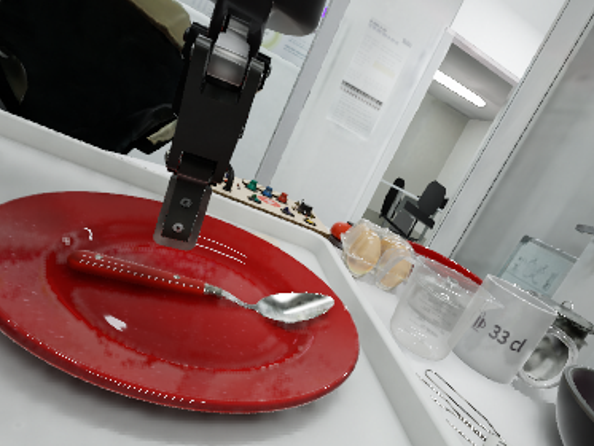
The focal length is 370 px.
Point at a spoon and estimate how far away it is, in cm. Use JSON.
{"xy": [282, 309], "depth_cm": 30.8}
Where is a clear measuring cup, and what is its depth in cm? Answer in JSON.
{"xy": [445, 309], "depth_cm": 34.5}
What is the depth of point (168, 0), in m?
1.200
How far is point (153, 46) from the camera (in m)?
1.236
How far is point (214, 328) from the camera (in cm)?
24.6
